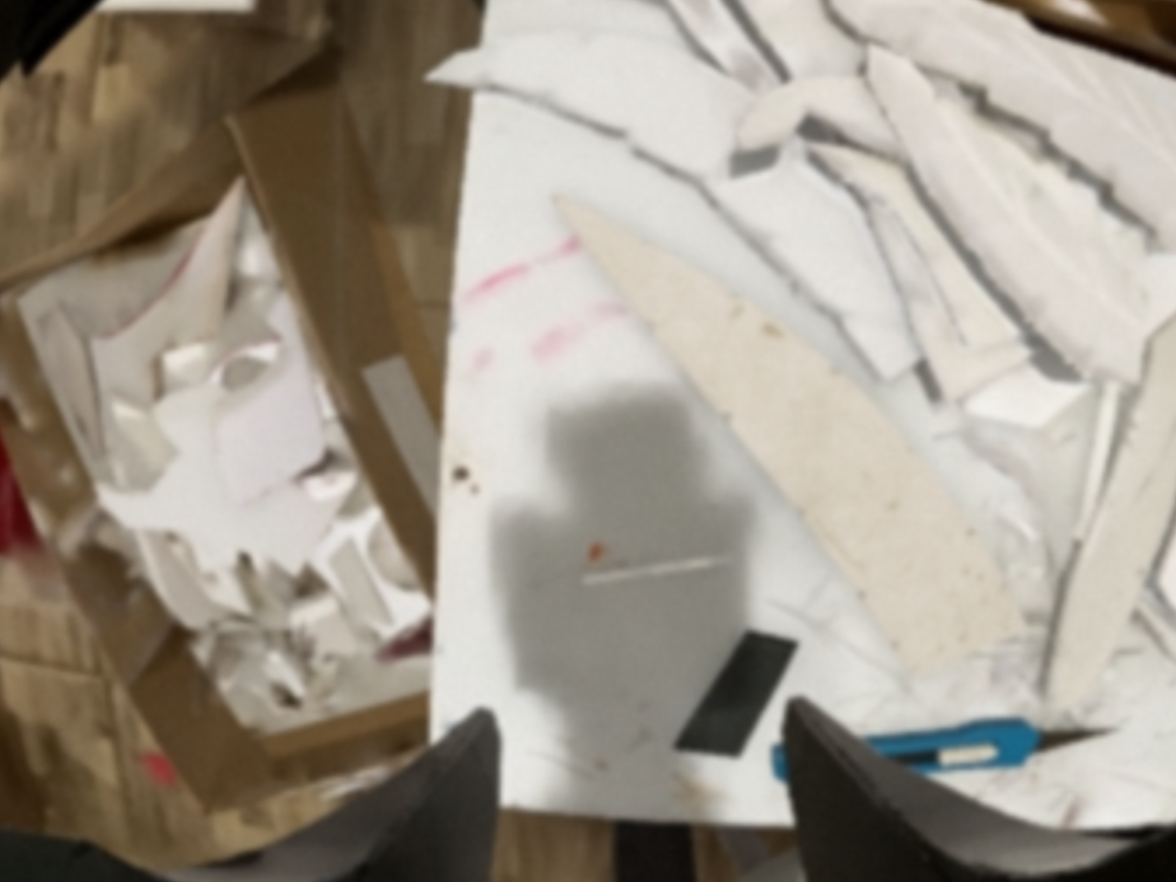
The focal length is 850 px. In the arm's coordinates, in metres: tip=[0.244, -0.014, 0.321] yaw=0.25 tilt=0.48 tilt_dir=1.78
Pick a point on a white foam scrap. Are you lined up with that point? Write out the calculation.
White foam scrap: at (901, 19)
Where the gripper would land: (627, 431)
Offset right in the image ≈ 0.113 m
Offset up in the image ≈ 0.176 m
Image right, in the arm's axes = (cos(yaw), sin(yaw)) = (cos(0.25), sin(0.25)) = (0.969, 0.247)
Image up, in the arm's axes = (-sin(yaw), cos(yaw)) = (-0.247, 0.969)
Move = offset right × image right + offset up × image up = 0.113 × (0.969, 0.247) + 0.176 × (-0.247, 0.969) = (0.066, 0.198) m
New position = tip + move = (0.244, -0.014) + (0.066, 0.198) = (0.310, 0.184) m
Distance to move = √(0.066² + 0.198²) = 0.209 m
Lined up (within 0.02 m)? 0.209 ≥ 0.02, so no
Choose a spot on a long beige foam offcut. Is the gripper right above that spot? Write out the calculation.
Long beige foam offcut: at (848, 502)
Where the gripper would land: (627, 431)
Offset right in the image ≈ 0.100 m
Offset up in the image ≈ -0.034 m
Image right, in the arm's axes = (cos(yaw), sin(yaw)) = (cos(0.25), sin(0.25)) = (0.969, 0.247)
Image up, in the arm's axes = (-sin(yaw), cos(yaw)) = (-0.247, 0.969)
Move = offset right × image right + offset up × image up = 0.100 × (0.969, 0.247) + (-0.034) × (-0.247, 0.969) = (0.105, -0.008) m
New position = tip + move = (0.244, -0.014) + (0.105, -0.008) = (0.349, -0.022) m
Distance to move = √(0.105² + (-0.008)²) = 0.105 m
Lined up (within 0.02 m)? 0.105 ≥ 0.02, so no
